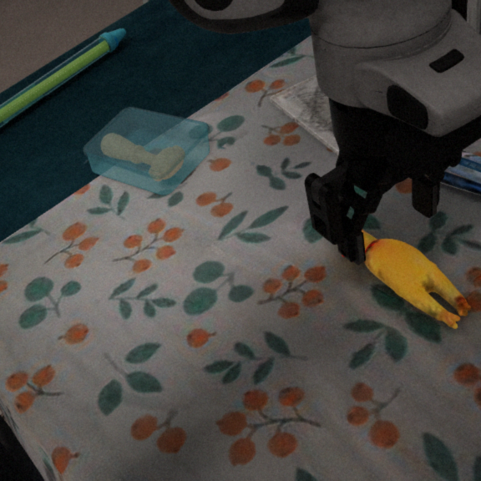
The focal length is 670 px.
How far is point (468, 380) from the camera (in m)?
0.525
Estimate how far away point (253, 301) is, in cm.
64.2
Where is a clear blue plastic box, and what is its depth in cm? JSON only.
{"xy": [173, 179], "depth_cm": 78.8}
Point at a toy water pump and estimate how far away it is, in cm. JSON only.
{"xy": [93, 52], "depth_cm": 108.2}
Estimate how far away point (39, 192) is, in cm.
87.6
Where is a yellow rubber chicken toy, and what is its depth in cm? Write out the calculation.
Pixel: (392, 257)
Edges: (397, 293), (426, 258)
Size in pixels = √((426 - 397)² + (293 - 258)²) = 45 px
Physical size ≈ 4.0 cm
Distance from the camera = focal length · physical size / size in pixels = 670 · 4.0 / 45 = 59.6 cm
